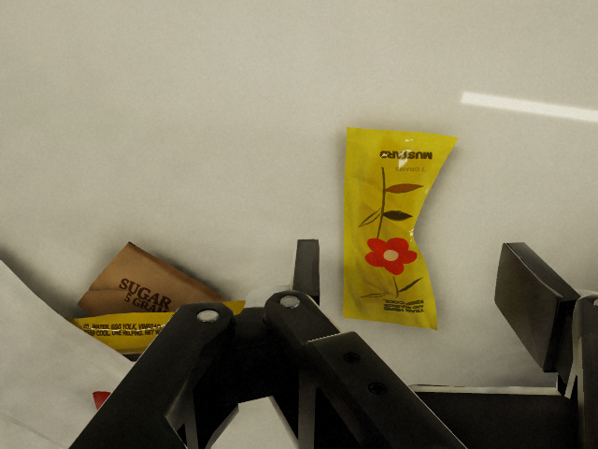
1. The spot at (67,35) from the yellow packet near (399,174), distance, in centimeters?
12.2
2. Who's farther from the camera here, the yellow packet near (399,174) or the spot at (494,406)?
yellow packet near (399,174)
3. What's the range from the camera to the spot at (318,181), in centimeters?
19.2
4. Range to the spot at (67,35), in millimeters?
175
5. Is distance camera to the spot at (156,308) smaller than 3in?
no
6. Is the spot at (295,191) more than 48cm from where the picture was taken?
no
